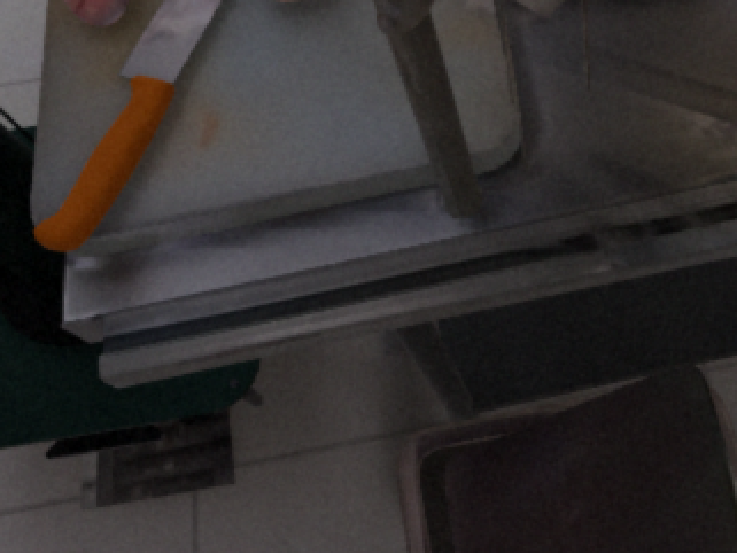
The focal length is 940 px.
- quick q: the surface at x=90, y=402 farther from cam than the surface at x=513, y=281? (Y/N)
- Y
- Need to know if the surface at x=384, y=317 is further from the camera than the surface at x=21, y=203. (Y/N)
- N
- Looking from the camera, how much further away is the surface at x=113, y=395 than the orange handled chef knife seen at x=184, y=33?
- 25.0 in
